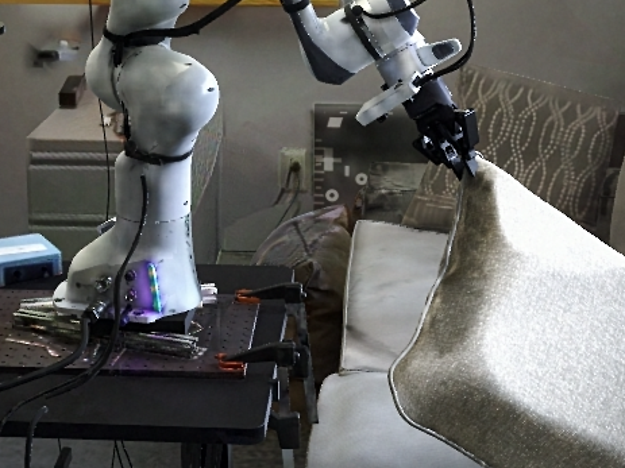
Work out how far the beige pillow at pixel 609,343 is from the camera's viewpoint. [cm] Roughly is fine. Write numbers in words.
=> Two hundred thirty-seven centimetres
Checking: how far is the thick cable at pixel 80,349 from my camera right now in cm? Roughly is fine. Write numbers in words.
=> Two hundred twelve centimetres
Which object lies further away from the lens, the black orange clamp at pixel 286,289 or the surface at 412,259?
=> The surface at 412,259
I'd like the distance from the camera to the surface at 501,378. [cm] Roughly is fine. Write numbers in words.
=> Two hundred twenty-one centimetres
